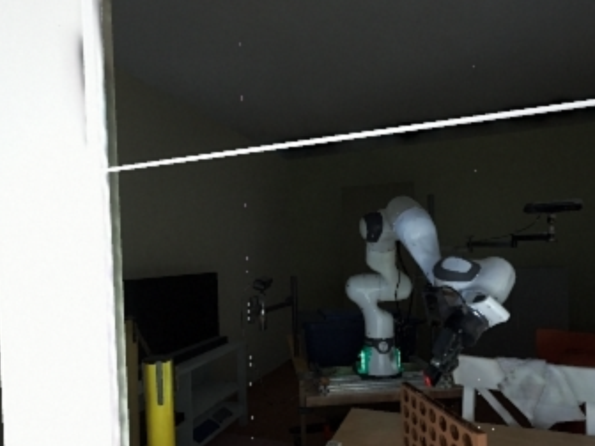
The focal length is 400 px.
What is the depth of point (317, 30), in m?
2.132
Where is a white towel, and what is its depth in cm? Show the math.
Location: (526, 392)
Opposite edges: (536, 359), (544, 422)
Apparent size = √((544 - 536)² + (422 - 359)²) = 64 px
Physical size ≈ 18.3 cm
Distance = focal length × physical size / apparent size = 400 × 18.3 / 64 = 114.4 cm
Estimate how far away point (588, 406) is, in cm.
114.3
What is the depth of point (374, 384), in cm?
152.6
